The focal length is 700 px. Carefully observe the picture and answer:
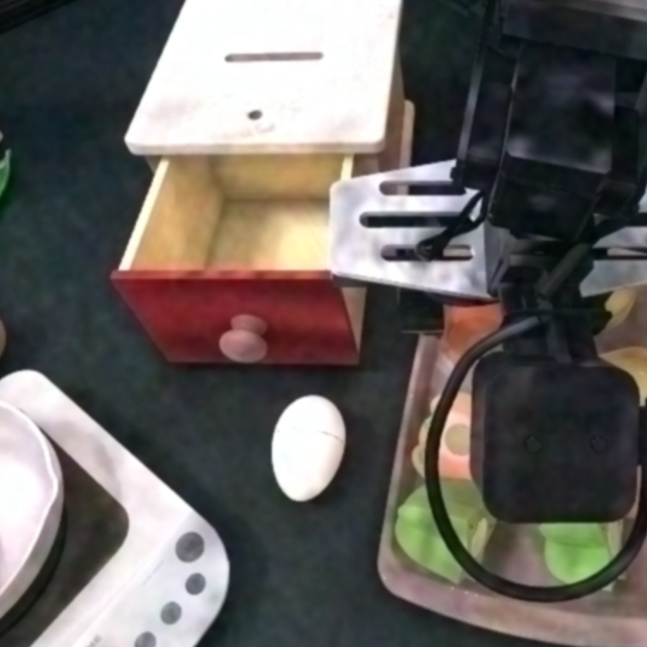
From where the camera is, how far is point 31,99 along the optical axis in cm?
61.2

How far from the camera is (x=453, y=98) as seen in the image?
530mm

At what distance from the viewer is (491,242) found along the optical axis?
0.243 meters

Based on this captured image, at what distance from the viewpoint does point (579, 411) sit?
0.206 meters

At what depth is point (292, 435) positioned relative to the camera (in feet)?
1.207

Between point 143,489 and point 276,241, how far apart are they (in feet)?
0.566

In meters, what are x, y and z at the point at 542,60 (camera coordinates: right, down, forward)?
(0.065, -0.079, 0.194)

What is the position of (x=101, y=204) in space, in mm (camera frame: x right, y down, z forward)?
(-160, -91, 531)

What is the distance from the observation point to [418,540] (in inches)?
13.28

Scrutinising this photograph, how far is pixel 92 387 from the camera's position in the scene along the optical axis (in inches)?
17.69

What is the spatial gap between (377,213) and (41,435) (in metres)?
0.200

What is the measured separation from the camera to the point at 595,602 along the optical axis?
0.333 m

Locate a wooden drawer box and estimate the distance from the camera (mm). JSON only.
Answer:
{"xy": [230, 231], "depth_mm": 475}
